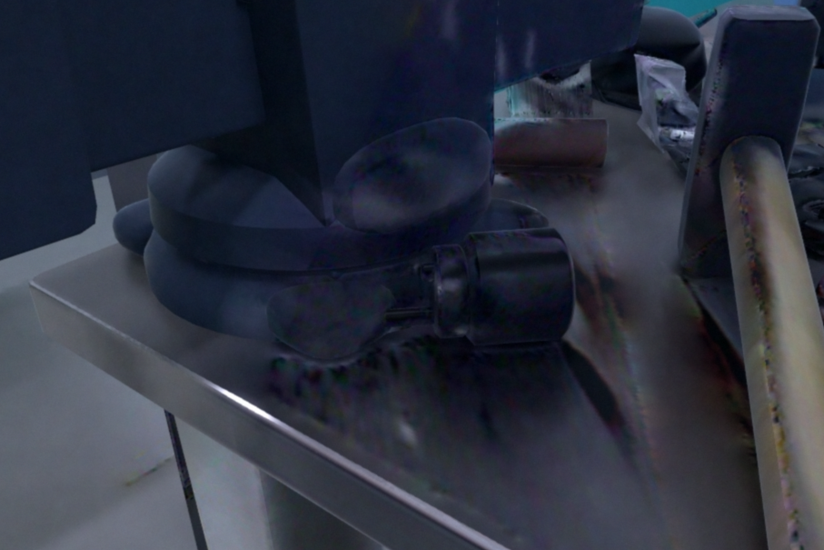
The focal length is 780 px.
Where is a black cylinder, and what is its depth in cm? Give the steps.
Location: (518, 296)
Edges: (474, 232), (481, 345)
Size in the image = √((481 - 474)² + (345 - 232)²) = 113 px
Physical size ≈ 4.9 cm
Depth = focal length · physical size / size in the image = 780 · 4.9 / 113 = 33.8 cm
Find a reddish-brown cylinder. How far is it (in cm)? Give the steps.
Location: (548, 139)
Edges: (551, 118), (551, 167)
Size in the image = 167 - 118 = 49 px
Physical size ≈ 3.3 cm
Depth = focal length · physical size / size in the image = 780 · 3.3 / 49 = 52.5 cm
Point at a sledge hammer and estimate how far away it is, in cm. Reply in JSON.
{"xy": [759, 217], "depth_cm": 31.5}
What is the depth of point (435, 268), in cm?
33.3
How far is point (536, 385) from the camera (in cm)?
33.0
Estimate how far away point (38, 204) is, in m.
0.280
